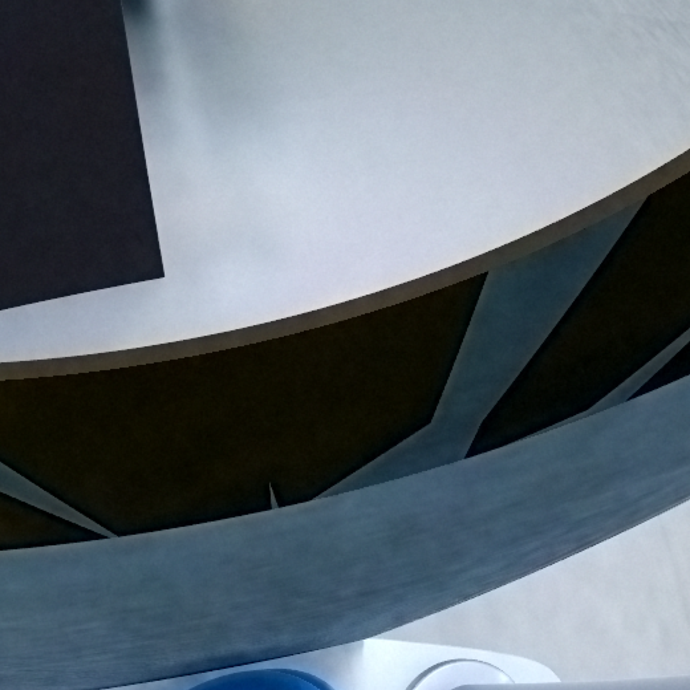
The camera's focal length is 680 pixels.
Distance from camera: which is greater, the spot at pixel 585,381 or the spot at pixel 323,657?
1) the spot at pixel 323,657
2) the spot at pixel 585,381

1) the spot at pixel 323,657

Estimate the distance from the camera to the spot at pixel 646,345.
1) 2 inches
2) 1 inch
3) 7 inches
4) 4 inches

2) 1 inch

What is the direct line distance between the spot at pixel 113,552 and the spot at pixel 323,657?
1) 13 inches
2) 7 inches
3) 25 inches
4) 4 inches

2) 7 inches

Check whether the distance from the camera to the spot at pixel 279,536 is below 0.4 inches.
1) No
2) Yes

1) No

